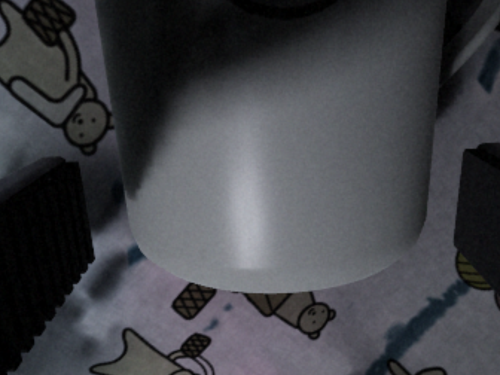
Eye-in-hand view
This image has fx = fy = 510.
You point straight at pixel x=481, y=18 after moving two inches to the right and one inch up.
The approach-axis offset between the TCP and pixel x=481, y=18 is two inches.
